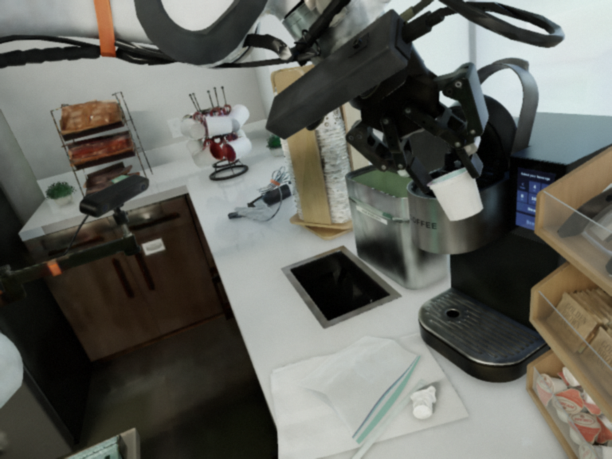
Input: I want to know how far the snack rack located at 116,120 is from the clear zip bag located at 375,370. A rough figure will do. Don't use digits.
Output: one hundred eighty-eight centimetres
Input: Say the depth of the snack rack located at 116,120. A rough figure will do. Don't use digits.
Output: one hundred ninety-nine centimetres
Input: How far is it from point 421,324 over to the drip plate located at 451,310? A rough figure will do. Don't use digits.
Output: six centimetres
